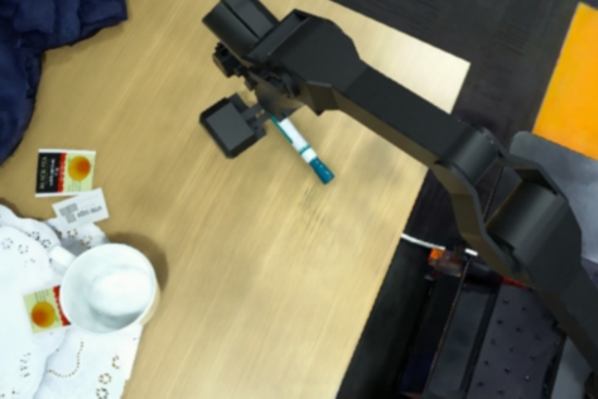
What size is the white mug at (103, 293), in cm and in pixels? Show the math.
True span ≈ 9.3 cm
Opposite edges: (103, 244), (103, 335)
Apparent span = 335 - 244 = 91 px
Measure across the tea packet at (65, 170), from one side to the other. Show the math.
True span ≈ 5.5 cm
Opposite edges: (64, 195), (66, 150)
Apparent span = √((66 - 64)² + (195 - 150)²) = 45 px
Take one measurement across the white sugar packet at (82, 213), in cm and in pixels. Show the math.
True span ≈ 3.7 cm
Opposite edges: (76, 195), (86, 224)
Apparent span = √((86 - 76)² + (224 - 195)²) = 31 px
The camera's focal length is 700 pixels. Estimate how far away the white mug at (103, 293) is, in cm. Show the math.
Depth = focal length × true span / apparent span = 700 × 9.3 / 91 = 71.5 cm
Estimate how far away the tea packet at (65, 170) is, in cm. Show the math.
Depth = focal length × true span / apparent span = 700 × 5.5 / 45 = 85.6 cm
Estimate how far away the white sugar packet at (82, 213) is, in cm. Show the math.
Depth = focal length × true span / apparent span = 700 × 3.7 / 31 = 83.5 cm
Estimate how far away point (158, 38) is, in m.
0.916
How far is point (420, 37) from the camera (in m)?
1.807
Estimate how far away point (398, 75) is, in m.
0.956
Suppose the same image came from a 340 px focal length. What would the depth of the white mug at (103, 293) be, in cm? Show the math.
Depth = focal length × true span / apparent span = 340 × 9.3 / 91 = 34.7 cm
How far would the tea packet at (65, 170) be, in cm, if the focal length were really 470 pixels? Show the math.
Depth = focal length × true span / apparent span = 470 × 5.5 / 45 = 57.4 cm
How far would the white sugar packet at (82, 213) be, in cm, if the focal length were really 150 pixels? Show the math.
Depth = focal length × true span / apparent span = 150 × 3.7 / 31 = 17.9 cm
